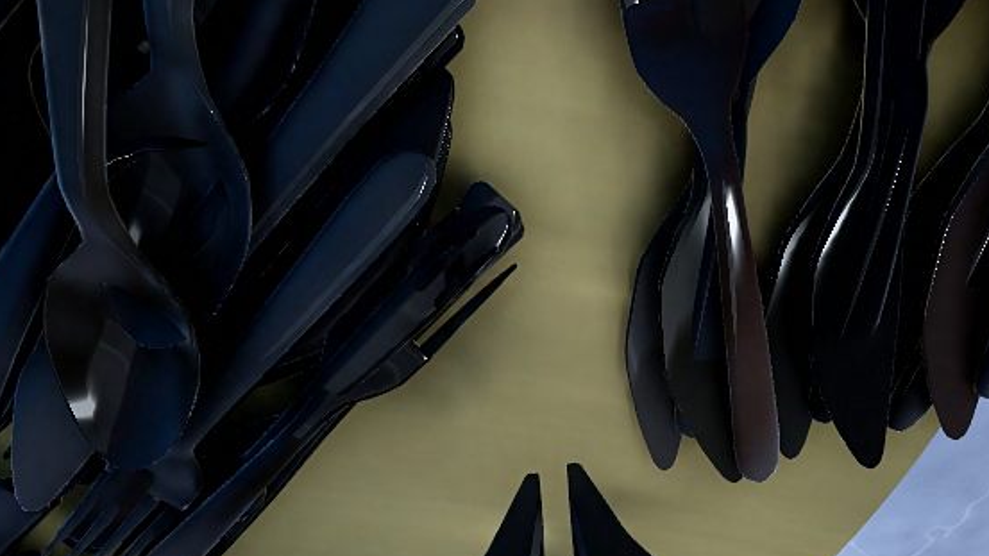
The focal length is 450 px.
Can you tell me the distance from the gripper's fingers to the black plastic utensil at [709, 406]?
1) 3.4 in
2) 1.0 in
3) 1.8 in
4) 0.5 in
3) 1.8 in
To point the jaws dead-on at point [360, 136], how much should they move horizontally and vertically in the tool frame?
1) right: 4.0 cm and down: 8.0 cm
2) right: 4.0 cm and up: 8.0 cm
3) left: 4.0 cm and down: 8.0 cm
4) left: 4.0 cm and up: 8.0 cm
4) left: 4.0 cm and up: 8.0 cm
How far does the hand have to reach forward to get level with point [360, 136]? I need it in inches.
0.8 in
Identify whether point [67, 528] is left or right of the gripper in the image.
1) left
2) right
1) left
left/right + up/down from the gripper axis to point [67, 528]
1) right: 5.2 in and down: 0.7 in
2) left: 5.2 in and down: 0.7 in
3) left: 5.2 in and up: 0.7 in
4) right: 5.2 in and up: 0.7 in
2) left: 5.2 in and down: 0.7 in
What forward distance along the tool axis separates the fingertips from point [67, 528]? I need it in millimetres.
9 mm
